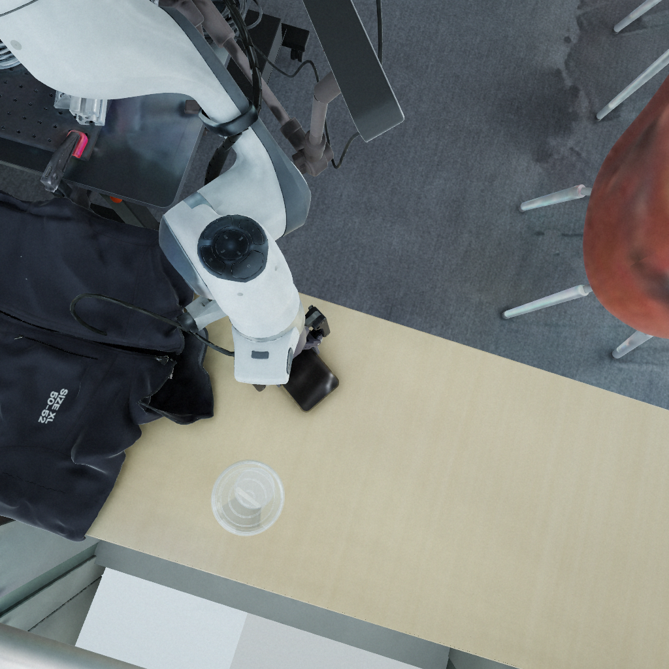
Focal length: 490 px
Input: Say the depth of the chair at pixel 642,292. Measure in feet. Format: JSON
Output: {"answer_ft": 3.6}
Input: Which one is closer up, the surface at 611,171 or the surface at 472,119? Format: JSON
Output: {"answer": "surface at 611,171"}
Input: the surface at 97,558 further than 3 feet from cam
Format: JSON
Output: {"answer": true}
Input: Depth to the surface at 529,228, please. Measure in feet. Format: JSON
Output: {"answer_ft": 5.4}
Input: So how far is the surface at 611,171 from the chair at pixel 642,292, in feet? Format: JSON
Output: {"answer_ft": 1.1}
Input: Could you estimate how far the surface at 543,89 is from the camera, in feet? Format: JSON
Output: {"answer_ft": 5.8}
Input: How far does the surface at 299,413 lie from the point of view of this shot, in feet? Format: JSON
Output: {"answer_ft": 2.6}
